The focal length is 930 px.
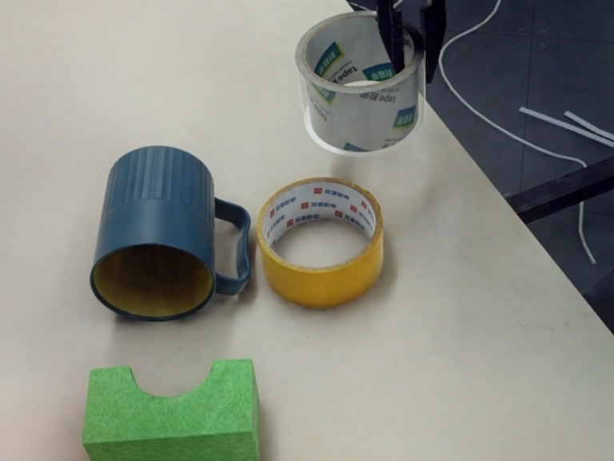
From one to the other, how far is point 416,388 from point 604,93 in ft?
4.81

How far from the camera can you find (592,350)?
0.60 metres

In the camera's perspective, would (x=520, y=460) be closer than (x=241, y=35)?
Yes

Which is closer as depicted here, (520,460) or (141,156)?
(520,460)

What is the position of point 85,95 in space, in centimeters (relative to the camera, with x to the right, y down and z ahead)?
(-19.1, -11.6, 80.3)

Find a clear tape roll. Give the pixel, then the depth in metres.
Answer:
(348, 109), 0.628 metres

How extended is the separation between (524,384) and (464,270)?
9.8 cm

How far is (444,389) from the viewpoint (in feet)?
1.95

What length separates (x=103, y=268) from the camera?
2.079ft

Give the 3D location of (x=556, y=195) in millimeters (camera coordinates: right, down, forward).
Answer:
(421, -59, 1569)

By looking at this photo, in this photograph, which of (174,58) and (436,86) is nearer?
(174,58)

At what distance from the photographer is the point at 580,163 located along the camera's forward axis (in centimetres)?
177.9

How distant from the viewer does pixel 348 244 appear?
0.68 meters

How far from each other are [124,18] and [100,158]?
185mm

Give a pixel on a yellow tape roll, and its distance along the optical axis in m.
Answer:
(342, 199), 0.673 m

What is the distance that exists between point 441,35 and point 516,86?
53.37 inches

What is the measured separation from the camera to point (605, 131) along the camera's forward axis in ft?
6.01

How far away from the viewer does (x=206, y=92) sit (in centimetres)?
79.5

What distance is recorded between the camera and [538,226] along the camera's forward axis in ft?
5.54

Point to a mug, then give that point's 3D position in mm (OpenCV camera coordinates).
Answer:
(153,249), at (-112, 14, 680)
